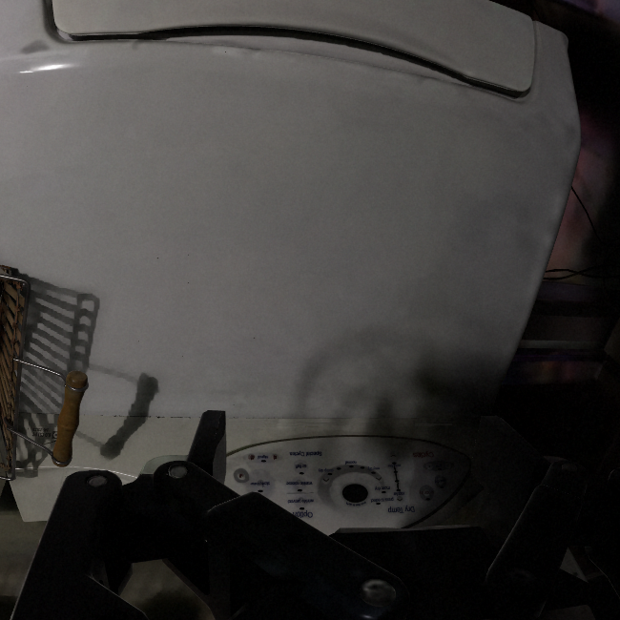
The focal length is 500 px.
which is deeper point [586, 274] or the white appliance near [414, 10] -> Farther: point [586, 274]
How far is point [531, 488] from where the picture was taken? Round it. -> Approximately 12 cm.
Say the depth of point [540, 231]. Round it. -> Around 57 cm.
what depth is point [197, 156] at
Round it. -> It's 46 cm away.
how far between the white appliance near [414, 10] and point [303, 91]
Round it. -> About 17 cm, straight-line.
